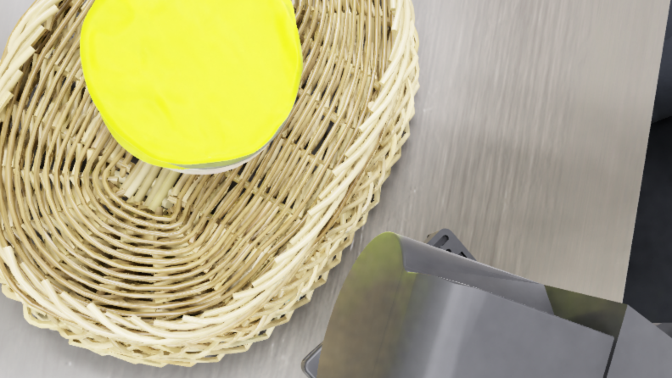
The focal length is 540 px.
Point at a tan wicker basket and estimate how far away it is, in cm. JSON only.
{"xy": [119, 303], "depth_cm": 25.8}
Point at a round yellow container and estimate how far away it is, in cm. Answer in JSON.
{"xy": [231, 50], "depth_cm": 22.8}
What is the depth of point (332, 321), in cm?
17.0
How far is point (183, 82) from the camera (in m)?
0.227
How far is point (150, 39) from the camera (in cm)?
22.4
